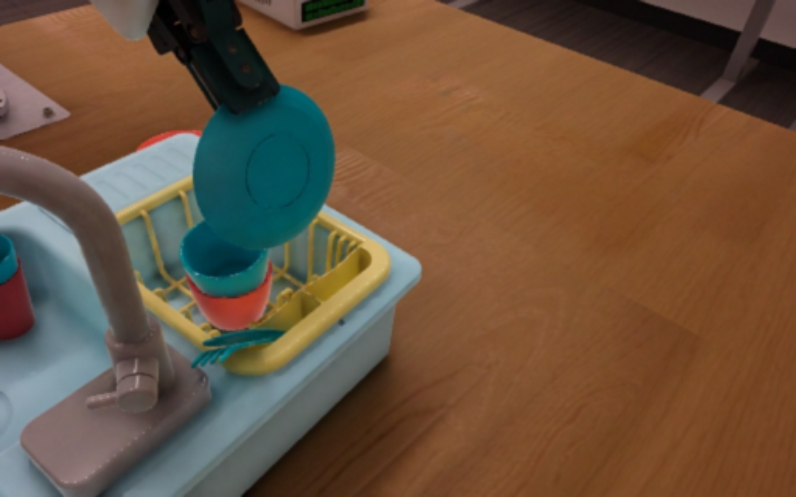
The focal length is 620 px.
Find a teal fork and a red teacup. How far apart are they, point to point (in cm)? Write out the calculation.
Teal fork: at (219, 353), depth ≈ 33.3 cm
Red teacup: at (227, 319), depth ≈ 43.2 cm
Gap across the image ≈ 2.4 cm
Depth gap = 43.2 − 33.3 = 9.9 cm
Total distance = √(gap across the image² + depth gap²) = √(2.4² + 9.9²) = 10.2 cm
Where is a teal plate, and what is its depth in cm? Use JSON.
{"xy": [249, 201], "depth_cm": 35.2}
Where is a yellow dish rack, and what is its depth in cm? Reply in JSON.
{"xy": [303, 308], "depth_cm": 41.1}
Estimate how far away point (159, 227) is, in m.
0.479
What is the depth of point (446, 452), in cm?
44.3
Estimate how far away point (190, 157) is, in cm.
51.5
